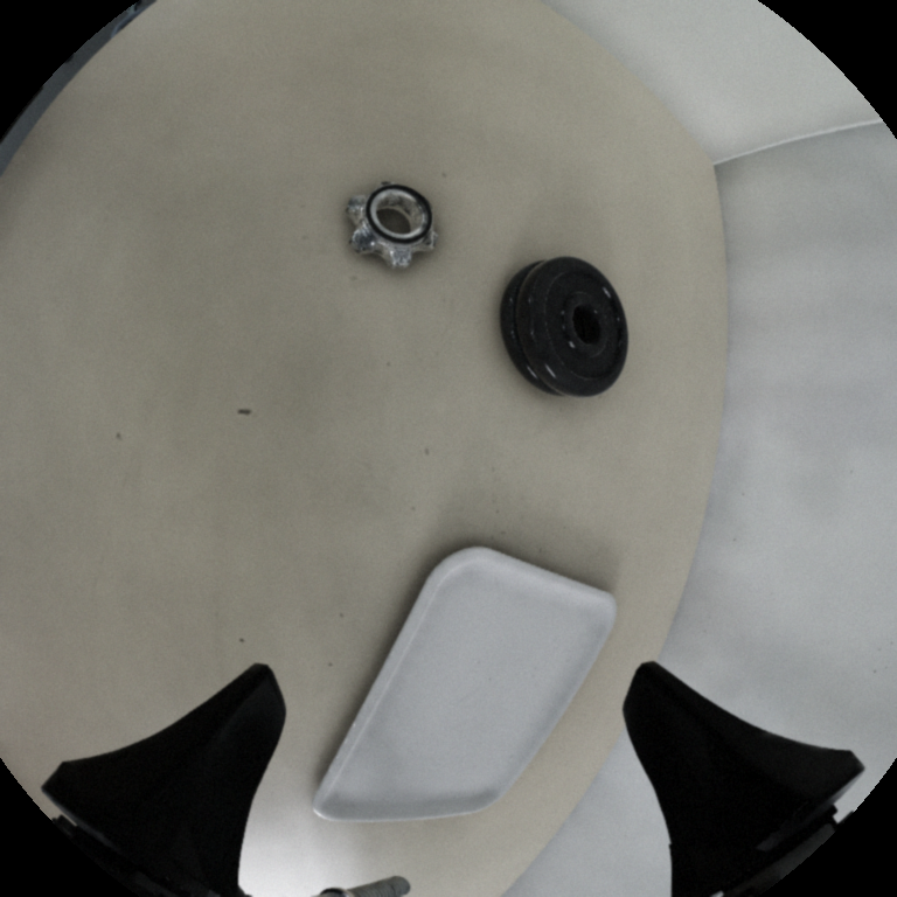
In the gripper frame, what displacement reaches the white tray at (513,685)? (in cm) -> right 4.9 cm / down 13.8 cm / forward 14.2 cm
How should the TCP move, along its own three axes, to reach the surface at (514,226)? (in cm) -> right 4.3 cm / up 19.9 cm / forward 17.0 cm
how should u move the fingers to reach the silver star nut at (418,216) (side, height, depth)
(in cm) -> left 1.8 cm / up 18.3 cm / forward 12.4 cm
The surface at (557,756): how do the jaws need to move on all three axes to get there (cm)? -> right 11.9 cm / down 30.0 cm / forward 16.9 cm
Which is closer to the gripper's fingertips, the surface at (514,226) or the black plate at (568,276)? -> the black plate at (568,276)
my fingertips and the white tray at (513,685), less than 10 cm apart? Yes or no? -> no
